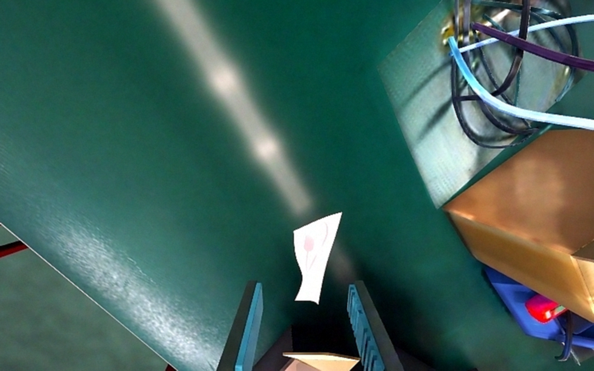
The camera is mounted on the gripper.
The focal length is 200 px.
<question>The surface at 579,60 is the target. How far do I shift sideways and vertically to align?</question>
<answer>Right: 14.5 centimeters, then up: 13.9 centimeters</answer>
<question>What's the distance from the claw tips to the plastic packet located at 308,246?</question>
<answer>6.9 centimeters</answer>
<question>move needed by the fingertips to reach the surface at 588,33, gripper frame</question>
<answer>Right: 25.4 centimeters, then up: 18.5 centimeters, then forward: 10.4 centimeters</answer>
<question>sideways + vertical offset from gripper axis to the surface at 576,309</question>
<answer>Right: 20.6 centimeters, then down: 2.7 centimeters</answer>
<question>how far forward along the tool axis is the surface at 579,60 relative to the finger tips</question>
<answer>1.7 centimeters</answer>
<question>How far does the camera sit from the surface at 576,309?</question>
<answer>14.9 centimeters</answer>
